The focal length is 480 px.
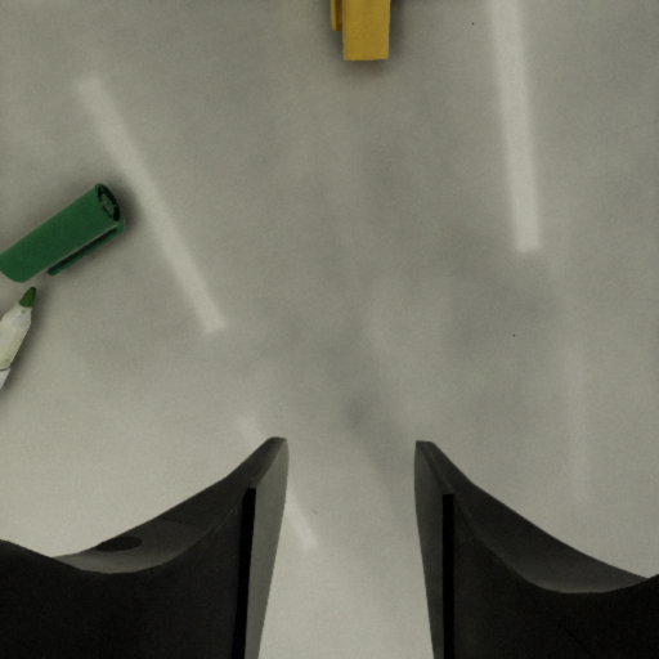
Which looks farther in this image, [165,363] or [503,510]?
[165,363]

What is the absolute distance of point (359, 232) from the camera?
14.7cm

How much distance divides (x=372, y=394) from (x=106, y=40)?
0.136 meters

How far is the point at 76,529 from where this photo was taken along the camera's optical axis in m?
0.223

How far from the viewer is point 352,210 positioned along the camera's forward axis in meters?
0.144

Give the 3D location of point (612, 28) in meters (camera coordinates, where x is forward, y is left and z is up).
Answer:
(0.119, -0.071, 0.075)

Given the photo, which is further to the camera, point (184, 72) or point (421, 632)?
point (421, 632)

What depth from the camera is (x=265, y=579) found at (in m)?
0.118

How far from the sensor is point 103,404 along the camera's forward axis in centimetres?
18.4

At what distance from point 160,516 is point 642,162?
153 mm

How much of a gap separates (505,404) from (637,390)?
4.8 centimetres

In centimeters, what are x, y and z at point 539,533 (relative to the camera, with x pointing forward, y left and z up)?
(8.0, -3.5, -3.4)

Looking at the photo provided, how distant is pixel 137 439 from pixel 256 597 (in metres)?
0.106

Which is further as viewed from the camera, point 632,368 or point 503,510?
point 632,368

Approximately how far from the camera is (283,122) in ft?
0.432

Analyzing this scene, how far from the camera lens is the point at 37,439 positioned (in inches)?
7.65

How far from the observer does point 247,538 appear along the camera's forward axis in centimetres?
10.1
